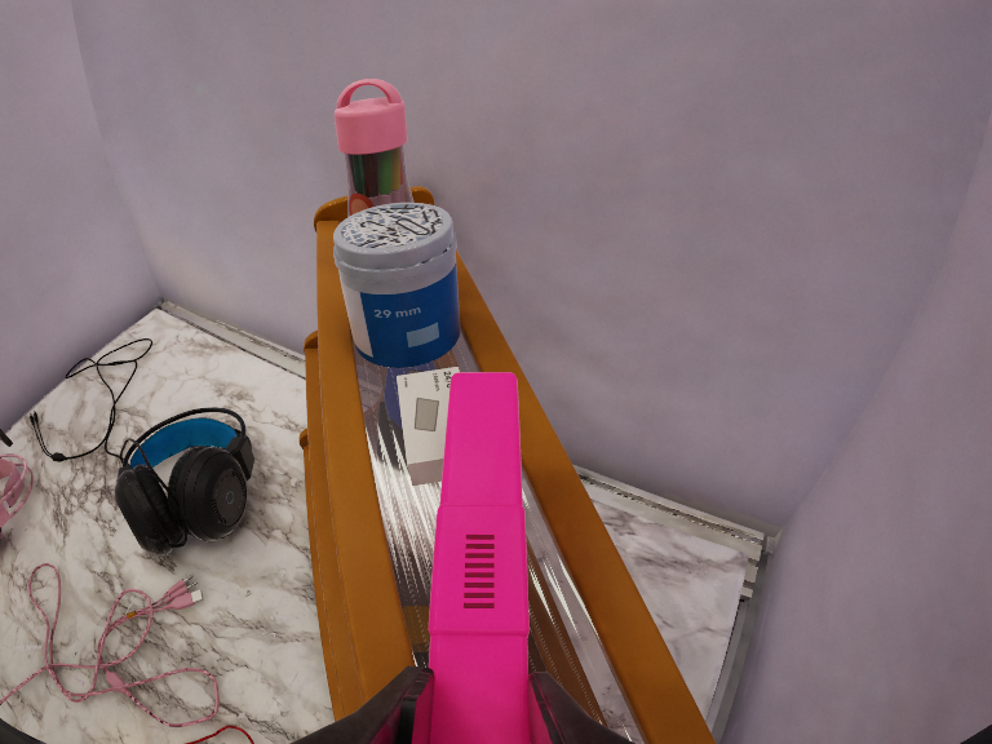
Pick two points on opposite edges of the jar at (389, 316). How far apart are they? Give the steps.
True size ≈ 5.8 cm
Opposite edges: (350, 322), (458, 306)
Apparent size = √((458 − 350)² + (322 − 306)²) = 109 px
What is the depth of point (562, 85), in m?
0.33
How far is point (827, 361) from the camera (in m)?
0.35
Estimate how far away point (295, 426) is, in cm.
62.3
